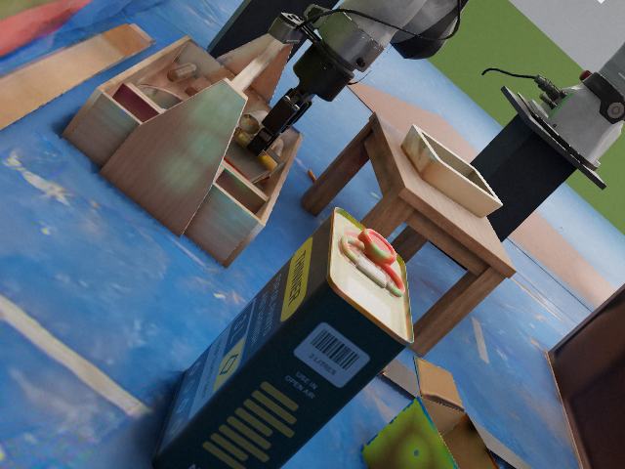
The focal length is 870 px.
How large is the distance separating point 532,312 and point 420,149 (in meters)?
0.892

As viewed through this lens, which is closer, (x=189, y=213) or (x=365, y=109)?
(x=189, y=213)

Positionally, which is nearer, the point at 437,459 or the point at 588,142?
the point at 437,459

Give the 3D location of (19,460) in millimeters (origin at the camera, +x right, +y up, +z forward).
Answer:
(-218, -168, 648)

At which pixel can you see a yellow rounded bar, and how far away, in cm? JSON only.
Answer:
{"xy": [266, 161], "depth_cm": 127.4}

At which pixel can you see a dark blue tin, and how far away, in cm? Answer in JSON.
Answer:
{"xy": [327, 289], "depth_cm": 66.9}

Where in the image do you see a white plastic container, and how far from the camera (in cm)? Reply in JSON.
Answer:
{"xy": [455, 184], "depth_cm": 132.9}

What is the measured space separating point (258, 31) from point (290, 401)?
1126mm

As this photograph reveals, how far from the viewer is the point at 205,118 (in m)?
1.039

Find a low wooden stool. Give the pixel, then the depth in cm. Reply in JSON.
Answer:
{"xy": [412, 192], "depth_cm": 121.9}

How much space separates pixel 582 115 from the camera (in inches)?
69.22

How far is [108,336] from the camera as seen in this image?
0.841 metres

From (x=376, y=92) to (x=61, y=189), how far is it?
1.948 m

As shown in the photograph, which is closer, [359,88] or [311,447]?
[311,447]

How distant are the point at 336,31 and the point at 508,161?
746 millimetres

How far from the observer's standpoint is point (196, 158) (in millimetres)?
1057

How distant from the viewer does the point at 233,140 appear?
4.513 feet

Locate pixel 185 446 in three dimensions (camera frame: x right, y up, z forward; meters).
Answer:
(-0.106, -0.176, 0.729)

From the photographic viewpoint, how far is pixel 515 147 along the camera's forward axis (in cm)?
182.3

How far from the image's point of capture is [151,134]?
1052 millimetres

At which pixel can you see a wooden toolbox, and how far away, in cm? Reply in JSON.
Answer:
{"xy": [195, 199], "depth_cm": 107.6}

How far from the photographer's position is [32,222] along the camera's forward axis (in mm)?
898

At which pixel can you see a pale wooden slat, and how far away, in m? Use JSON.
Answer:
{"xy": [96, 53], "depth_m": 1.334}
